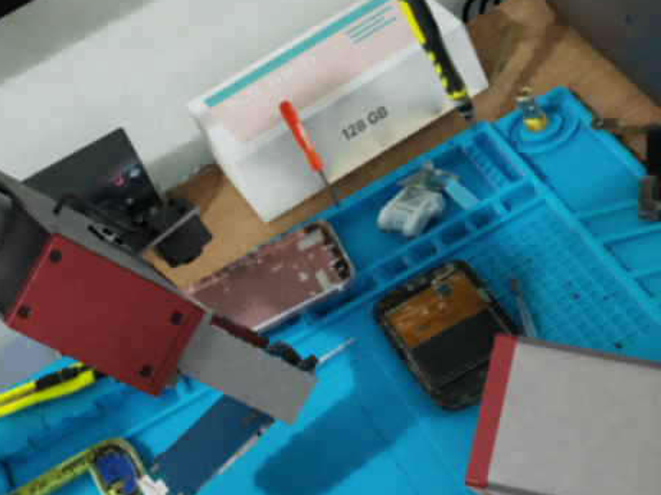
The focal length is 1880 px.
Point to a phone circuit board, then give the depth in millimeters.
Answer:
(176, 474), 880 millimeters

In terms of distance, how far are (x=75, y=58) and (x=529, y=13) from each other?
0.287 m

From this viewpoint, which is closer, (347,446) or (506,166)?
(347,446)

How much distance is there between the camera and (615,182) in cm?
103.4

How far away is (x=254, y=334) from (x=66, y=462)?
0.168 meters

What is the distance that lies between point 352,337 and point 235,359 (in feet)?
0.619

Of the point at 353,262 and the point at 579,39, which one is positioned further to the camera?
the point at 579,39

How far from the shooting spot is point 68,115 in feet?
3.910

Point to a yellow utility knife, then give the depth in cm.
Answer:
[35, 389], 106.4 cm

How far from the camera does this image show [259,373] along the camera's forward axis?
846mm

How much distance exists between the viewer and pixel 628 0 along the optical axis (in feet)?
3.242

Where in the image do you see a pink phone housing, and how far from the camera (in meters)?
(316, 249), 1.073 meters

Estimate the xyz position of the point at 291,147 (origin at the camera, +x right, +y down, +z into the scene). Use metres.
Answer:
(-0.023, -0.059, 1.112)

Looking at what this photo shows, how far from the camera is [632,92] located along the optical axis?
109.3 cm

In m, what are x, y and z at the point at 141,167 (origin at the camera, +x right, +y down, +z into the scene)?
(-0.113, -0.048, 1.123)

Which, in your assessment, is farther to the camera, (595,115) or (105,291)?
(595,115)

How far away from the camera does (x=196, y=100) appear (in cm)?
116.9

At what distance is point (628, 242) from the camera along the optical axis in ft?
3.259

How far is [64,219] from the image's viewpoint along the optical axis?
830 millimetres

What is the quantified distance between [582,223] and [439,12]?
0.190 metres
